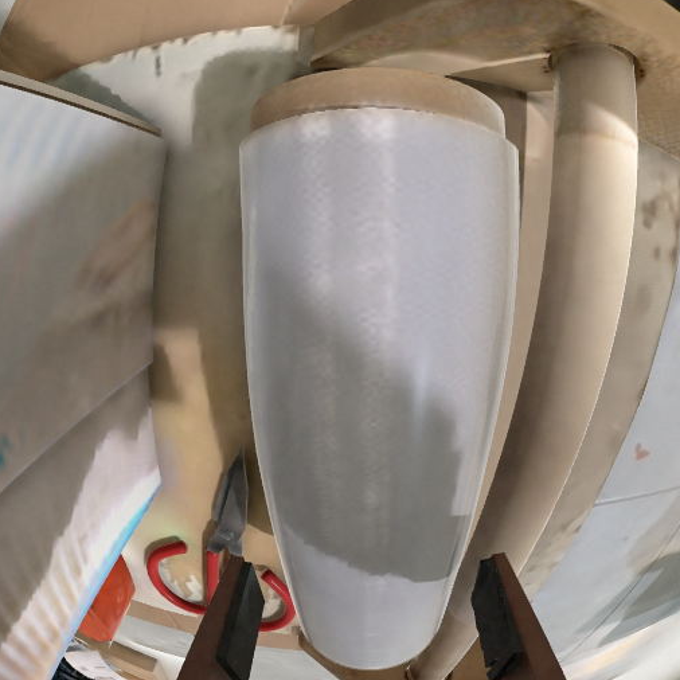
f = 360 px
- Estimate depth: the white film roll located at column 399, row 269.
[a] 6.2 cm [b] 3.3 cm [c] 1.7 cm [d] 11.9 cm
- [a]
- Under 24 cm from the camera, the spot at pixel column 475, row 570?
[a] Yes [b] No
- [a]
- Please report the distance between the lens and the red handled scissors located at column 230, row 519.
[a] 17.8 cm [b] 31.2 cm
- [a]
- What distance is there between the spot at pixel column 73, row 559 and the red handled scissors located at column 230, row 519?
[a] 9.5 cm [b] 16.5 cm [c] 5.4 cm
- [a]
- Estimate the distance that separates the white film roll located at column 399, row 269 and the spot at pixel column 141, row 409.
[a] 30.7 cm [b] 14.9 cm
- [b]
- How far back from the lens is the spot at pixel column 65, row 457?
[a] 2.8 cm [b] 5.2 cm [c] 9.7 cm [d] 1.5 cm
- [c]
- Depth to the spot at pixel column 113, row 609, please.
[a] 9.0 cm [b] 18.5 cm
- [b]
